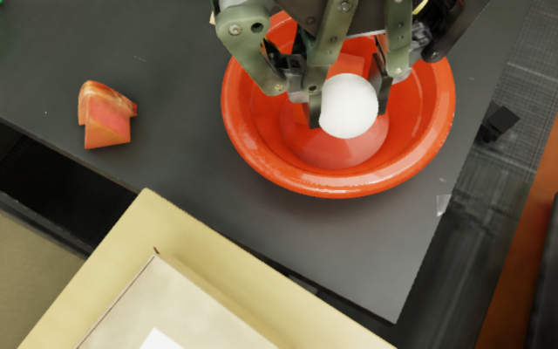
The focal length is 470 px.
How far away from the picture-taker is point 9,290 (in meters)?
0.511

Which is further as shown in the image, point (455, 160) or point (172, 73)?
point (172, 73)

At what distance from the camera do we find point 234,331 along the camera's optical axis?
0.270m

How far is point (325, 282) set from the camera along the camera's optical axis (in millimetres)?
347

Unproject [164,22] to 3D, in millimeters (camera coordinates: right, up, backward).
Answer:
(-112, 149, -461)

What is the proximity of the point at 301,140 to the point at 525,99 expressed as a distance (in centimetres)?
106.5

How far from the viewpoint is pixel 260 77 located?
0.238 m

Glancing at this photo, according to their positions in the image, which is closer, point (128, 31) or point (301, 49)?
point (301, 49)

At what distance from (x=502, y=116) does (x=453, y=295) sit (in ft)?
1.418

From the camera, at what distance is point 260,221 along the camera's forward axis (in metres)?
0.370

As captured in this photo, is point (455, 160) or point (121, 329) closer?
point (121, 329)

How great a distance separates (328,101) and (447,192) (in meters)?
0.150

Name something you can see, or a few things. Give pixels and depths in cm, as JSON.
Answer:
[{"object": "red block", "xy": [105, 108], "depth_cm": 39.1}, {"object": "white ball", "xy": [340, 105], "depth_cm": 27.2}]

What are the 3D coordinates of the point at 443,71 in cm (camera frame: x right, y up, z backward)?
(12.3, 7.7, -35.2)

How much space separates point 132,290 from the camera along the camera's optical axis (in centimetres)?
28.4

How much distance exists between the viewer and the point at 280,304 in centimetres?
31.9

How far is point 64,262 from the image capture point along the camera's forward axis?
565 millimetres

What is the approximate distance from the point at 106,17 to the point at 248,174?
0.229 meters
